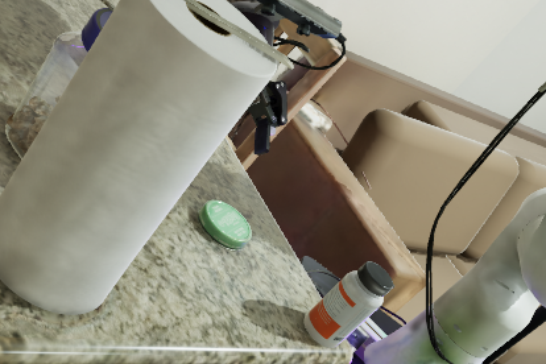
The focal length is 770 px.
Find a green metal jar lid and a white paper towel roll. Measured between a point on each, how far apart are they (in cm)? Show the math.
Green metal jar lid: pixel (224, 218), depth ~ 93.0 cm
White paper towel roll: pixel (77, 219), depth ~ 61.4 cm
Offset across the image ~ 14.1 cm
Depth offset = 93.0 - 61.4 = 31.6 cm
Total distance = sqrt(offset across the image**2 + depth offset**2) = sqrt(14.1**2 + 31.6**2) = 34.6 cm
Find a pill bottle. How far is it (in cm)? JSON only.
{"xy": [327, 317], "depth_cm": 86.3}
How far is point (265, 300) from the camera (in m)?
0.884
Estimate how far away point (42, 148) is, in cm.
62.4
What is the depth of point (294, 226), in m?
2.074
